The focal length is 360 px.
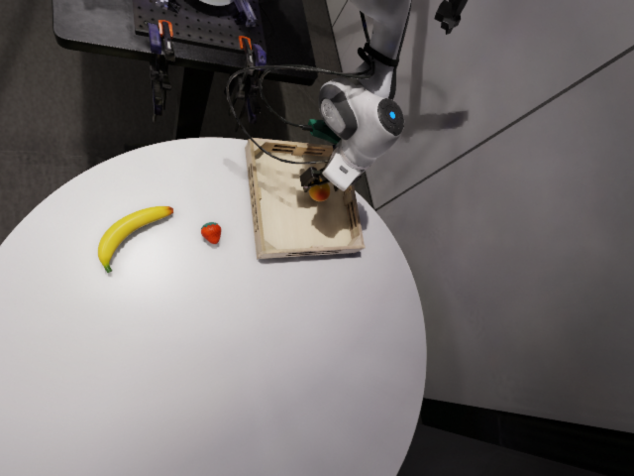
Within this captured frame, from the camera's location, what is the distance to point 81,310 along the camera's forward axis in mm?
721

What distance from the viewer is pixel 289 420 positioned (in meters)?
0.809

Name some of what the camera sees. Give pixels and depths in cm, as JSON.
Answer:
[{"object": "yellow banana", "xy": [142, 220], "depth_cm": 77.6}]

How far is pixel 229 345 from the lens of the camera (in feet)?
2.640

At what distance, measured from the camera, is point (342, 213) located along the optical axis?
39.76 inches

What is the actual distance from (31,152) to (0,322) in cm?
103.4

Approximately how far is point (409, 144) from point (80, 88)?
4.721 feet

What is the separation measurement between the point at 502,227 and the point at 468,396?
2.410 feet

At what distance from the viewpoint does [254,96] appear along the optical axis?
978 mm

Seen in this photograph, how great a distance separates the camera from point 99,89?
1590mm

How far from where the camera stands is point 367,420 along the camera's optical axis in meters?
0.877

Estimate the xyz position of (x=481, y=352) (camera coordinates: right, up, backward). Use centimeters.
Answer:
(66.0, -45.7, -137.9)

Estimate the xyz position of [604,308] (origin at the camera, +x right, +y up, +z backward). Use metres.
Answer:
(0.832, -0.205, -0.974)

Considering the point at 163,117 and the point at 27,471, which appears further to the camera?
the point at 163,117

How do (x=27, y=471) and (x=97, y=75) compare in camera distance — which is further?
(x=97, y=75)

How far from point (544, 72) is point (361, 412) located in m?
1.147

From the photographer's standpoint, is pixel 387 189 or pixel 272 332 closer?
pixel 272 332

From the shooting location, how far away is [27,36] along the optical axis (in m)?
1.538
